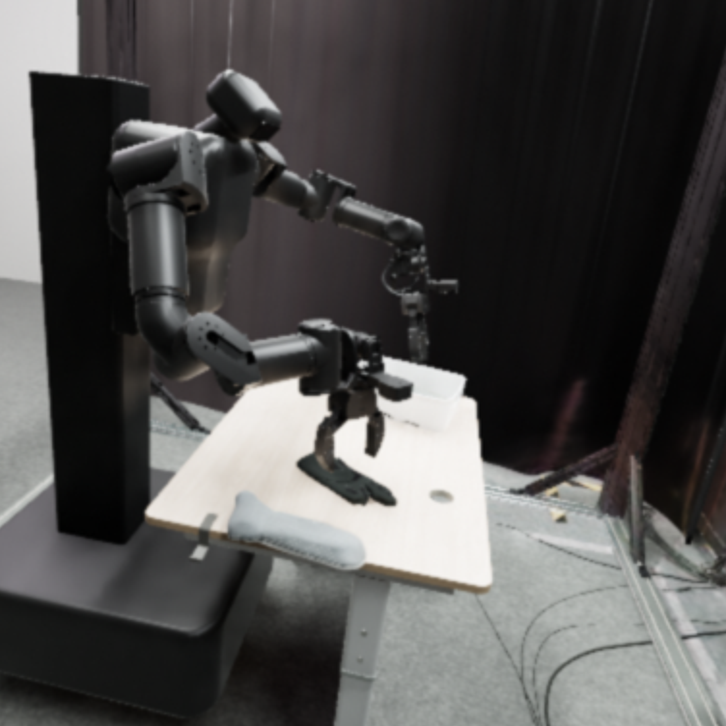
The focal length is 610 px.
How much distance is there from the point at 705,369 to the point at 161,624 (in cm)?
204.4

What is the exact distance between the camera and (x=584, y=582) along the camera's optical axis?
2.04 metres

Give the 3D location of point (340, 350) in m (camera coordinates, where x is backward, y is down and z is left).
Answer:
(-1.125, -0.024, 0.043)

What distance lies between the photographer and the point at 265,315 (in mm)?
2756

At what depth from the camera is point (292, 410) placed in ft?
4.95

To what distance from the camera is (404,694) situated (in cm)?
152.6

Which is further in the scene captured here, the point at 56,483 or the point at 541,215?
the point at 541,215

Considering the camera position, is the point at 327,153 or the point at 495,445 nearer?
the point at 327,153

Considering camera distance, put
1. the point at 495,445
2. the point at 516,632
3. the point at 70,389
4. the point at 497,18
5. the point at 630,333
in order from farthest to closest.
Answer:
the point at 495,445, the point at 630,333, the point at 497,18, the point at 516,632, the point at 70,389

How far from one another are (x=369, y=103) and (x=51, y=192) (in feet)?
5.50

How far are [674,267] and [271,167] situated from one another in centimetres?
141.9

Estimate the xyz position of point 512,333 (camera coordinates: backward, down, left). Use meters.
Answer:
(-2.626, -0.127, -0.622)

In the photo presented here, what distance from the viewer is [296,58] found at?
2473mm

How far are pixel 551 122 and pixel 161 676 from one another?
2262 mm

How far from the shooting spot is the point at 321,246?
8.668ft

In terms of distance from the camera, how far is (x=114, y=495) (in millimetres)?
1364

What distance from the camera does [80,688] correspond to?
1277mm
